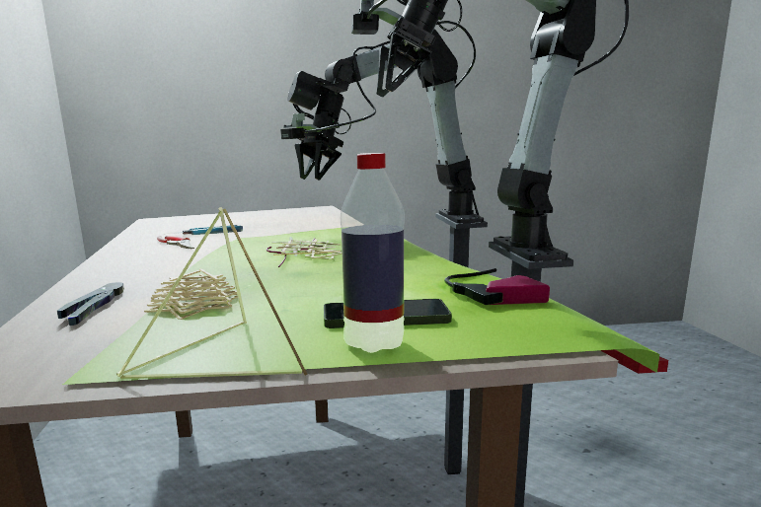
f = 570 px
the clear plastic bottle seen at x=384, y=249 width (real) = 2.6 inches
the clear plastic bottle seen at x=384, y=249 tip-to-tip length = 7.7 inches
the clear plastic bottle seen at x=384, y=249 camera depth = 23.5 inches
